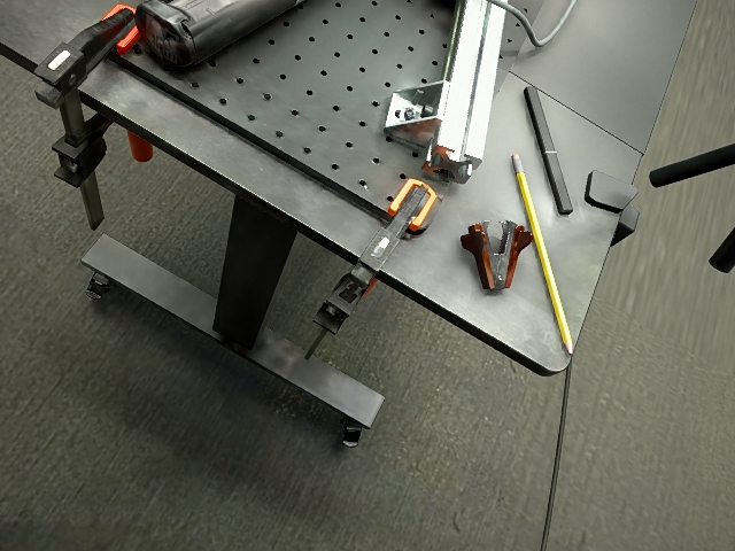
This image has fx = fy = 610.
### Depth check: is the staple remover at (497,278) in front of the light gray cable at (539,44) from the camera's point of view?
Yes

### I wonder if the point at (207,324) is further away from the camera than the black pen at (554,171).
Yes

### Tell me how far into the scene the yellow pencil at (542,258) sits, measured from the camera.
0.519 meters

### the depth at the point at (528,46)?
0.620 meters

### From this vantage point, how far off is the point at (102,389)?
1.102 meters

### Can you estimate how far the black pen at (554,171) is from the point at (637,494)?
1.023 meters

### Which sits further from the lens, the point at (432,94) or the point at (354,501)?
The point at (354,501)

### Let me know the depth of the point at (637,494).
1.308 meters

